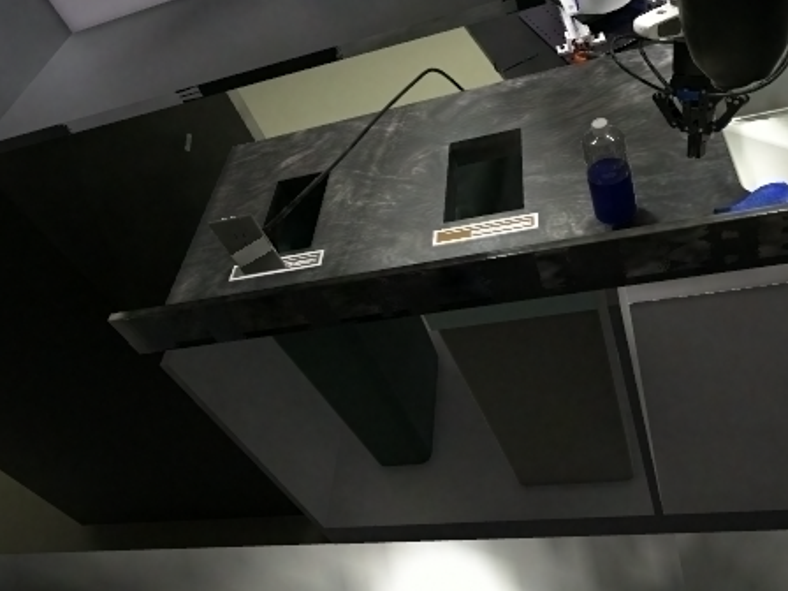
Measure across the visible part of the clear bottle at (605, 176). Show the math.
True size ≈ 6.4 cm
Opposite edges: (587, 179), (631, 172)
Size in pixels = √((631 − 587)² + (179 − 172)²) = 45 px
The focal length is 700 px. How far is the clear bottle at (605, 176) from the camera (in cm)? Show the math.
Distance = focal length × true size ÷ size in pixels = 700 × 6.4 ÷ 45 = 99.6 cm
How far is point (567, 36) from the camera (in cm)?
165.6
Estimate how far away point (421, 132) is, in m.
1.474
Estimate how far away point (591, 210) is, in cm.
114.7
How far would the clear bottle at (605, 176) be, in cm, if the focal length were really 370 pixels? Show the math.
Distance = focal length × true size ÷ size in pixels = 370 × 6.4 ÷ 45 = 52.6 cm
